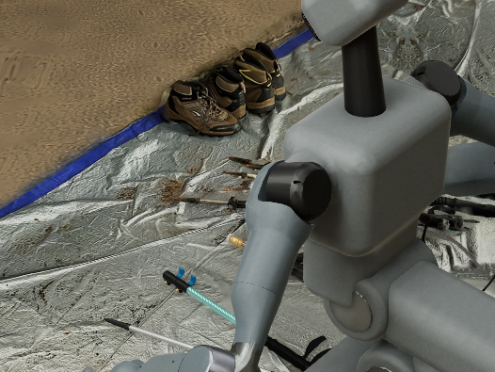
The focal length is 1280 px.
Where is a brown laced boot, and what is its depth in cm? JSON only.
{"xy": [174, 109], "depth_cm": 379.7}
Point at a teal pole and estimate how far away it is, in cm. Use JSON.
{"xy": [173, 280], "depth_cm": 322.0}
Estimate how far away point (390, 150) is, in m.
2.218
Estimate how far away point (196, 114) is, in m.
3.787
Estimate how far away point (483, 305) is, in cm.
237.5
